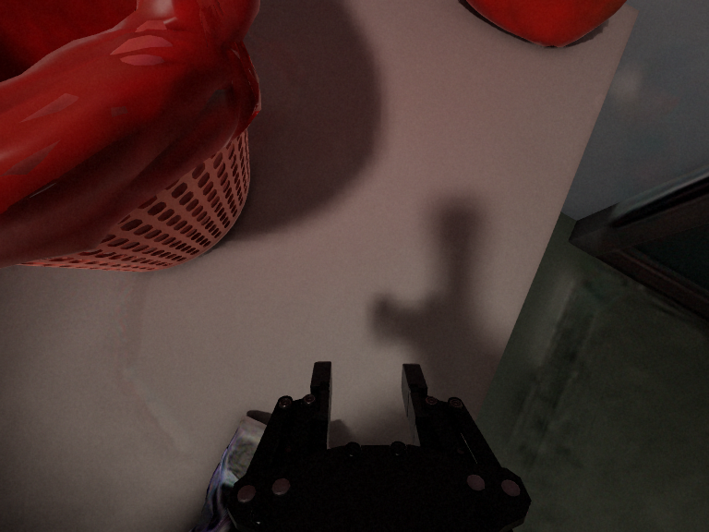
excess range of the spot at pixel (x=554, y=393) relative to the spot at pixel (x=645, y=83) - 27.9 centimeters.
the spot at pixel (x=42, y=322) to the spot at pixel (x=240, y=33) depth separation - 20.7 centimeters.
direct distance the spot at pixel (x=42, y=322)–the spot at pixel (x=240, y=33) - 34.4 centimeters.
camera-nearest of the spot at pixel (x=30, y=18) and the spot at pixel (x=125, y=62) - The spot at pixel (x=125, y=62).
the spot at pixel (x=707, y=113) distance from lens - 55.9 centimeters.
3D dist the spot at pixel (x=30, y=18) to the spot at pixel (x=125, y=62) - 29.2 centimeters.
